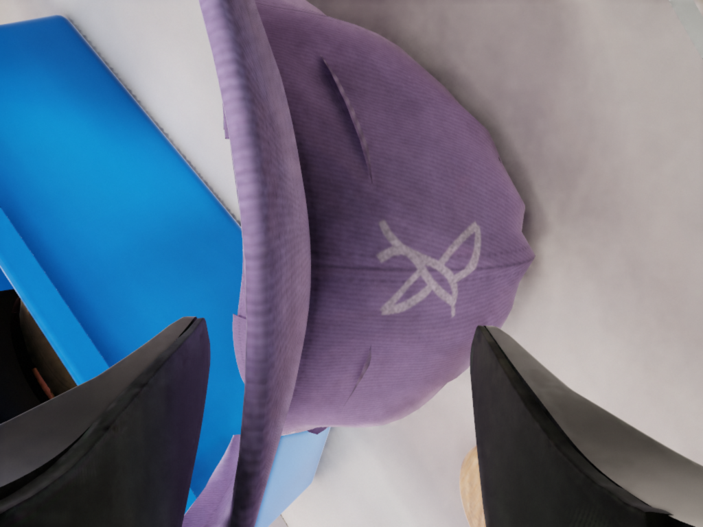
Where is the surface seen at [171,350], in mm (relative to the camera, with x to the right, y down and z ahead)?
(-29, 14, 121)

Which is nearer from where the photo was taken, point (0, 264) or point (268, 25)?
point (268, 25)

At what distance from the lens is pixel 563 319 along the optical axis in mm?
246

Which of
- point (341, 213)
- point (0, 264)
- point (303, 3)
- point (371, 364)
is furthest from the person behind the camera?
point (0, 264)

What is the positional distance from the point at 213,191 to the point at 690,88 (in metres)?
0.34

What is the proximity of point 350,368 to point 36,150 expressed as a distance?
317mm

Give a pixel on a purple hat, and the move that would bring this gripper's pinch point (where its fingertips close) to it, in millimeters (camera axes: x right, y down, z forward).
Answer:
(396, 269), offset (14, -9, 50)

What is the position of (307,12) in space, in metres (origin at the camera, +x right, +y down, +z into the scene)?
(-0.013, -0.075, 0.221)

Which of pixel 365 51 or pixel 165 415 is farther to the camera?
pixel 365 51

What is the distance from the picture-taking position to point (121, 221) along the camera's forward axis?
428mm

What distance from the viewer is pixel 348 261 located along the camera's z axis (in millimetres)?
189

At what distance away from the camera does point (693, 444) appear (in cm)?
22.6

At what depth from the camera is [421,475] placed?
1.375 feet

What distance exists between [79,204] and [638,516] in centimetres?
41.0

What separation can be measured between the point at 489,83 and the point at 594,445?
0.15m

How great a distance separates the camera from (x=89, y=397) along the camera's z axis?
10.1 centimetres

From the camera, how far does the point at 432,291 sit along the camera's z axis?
197 millimetres

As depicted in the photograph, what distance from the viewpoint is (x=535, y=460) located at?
10.0 cm
